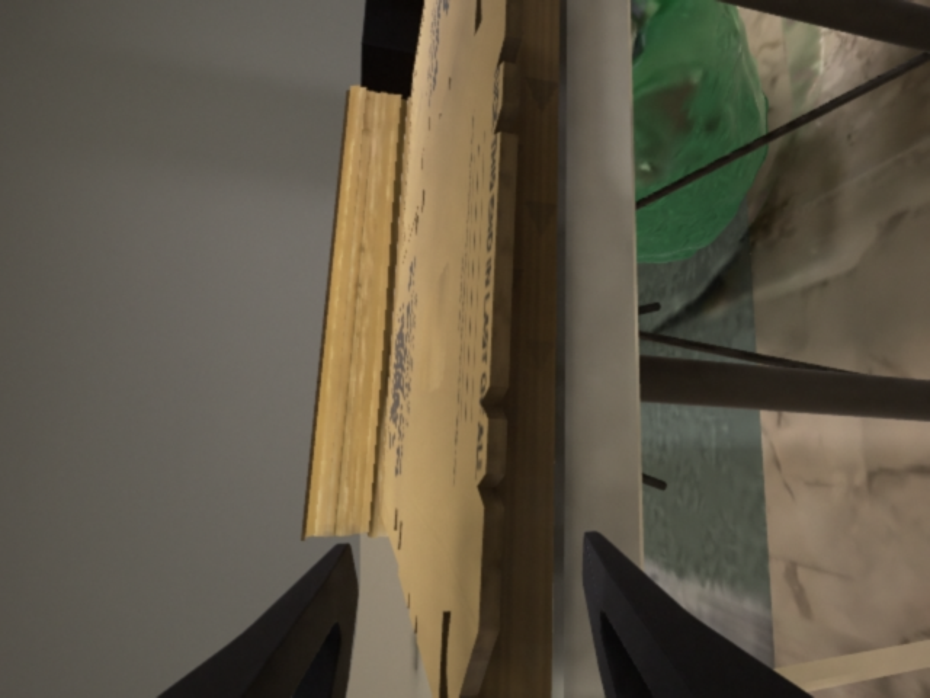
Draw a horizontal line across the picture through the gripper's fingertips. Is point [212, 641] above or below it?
below
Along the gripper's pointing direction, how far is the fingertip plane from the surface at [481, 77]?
approx. 3.4 inches
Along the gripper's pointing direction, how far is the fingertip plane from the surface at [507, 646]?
approx. 0.5 inches
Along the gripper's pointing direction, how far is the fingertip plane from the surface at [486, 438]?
approx. 0.4 inches
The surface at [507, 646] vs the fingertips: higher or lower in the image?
lower
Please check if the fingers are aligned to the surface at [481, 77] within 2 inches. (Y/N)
N
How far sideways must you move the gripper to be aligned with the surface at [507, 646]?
right: 0.4 inches
